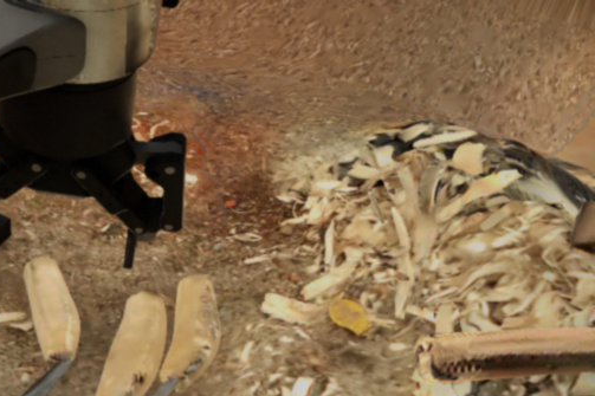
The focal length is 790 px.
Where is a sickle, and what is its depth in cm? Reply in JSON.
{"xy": [180, 365], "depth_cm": 71.6}
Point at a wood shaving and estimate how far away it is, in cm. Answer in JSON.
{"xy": [431, 195], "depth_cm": 87.8}
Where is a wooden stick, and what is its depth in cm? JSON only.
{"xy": [505, 349], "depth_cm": 61.8}
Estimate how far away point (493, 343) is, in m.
0.619
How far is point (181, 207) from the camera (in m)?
0.474
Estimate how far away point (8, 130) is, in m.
0.413
